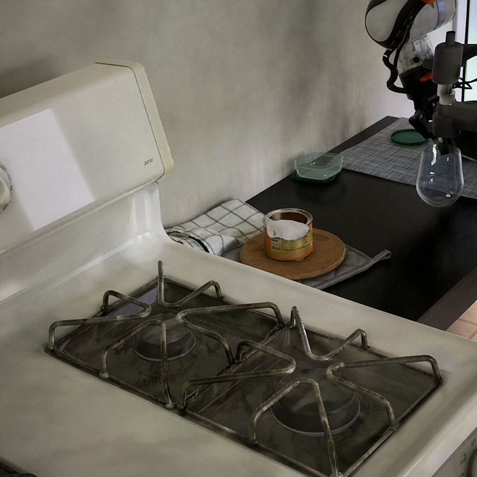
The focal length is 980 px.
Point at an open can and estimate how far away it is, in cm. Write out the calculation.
Pixel: (278, 241)
Opposite edges: (263, 235), (312, 234)
Size in the image = √((312 − 263)² + (235 − 234)²) = 49 px
Physical size ≈ 8.3 cm
Depth = focal length × physical size / size in the image = 980 × 8.3 / 49 = 166.0 cm
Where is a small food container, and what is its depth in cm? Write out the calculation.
Pixel: (330, 166)
Opposite edges: (293, 165), (341, 165)
Size in the image = 341 − 293 = 48 px
Physical size ≈ 10.0 cm
Depth = focal length × physical size / size in the image = 980 × 10.0 / 48 = 204.2 cm
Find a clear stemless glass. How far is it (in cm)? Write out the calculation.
Pixel: (443, 173)
Opposite edges: (439, 144), (439, 207)
Size in the image = 207 − 144 = 63 px
Physical size ≈ 12.3 cm
Depth = focal length × physical size / size in the image = 980 × 12.3 / 63 = 191.3 cm
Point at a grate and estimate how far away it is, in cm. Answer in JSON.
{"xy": [161, 323], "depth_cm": 118.4}
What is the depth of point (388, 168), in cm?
205.4
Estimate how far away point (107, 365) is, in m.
1.21
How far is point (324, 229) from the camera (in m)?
1.82
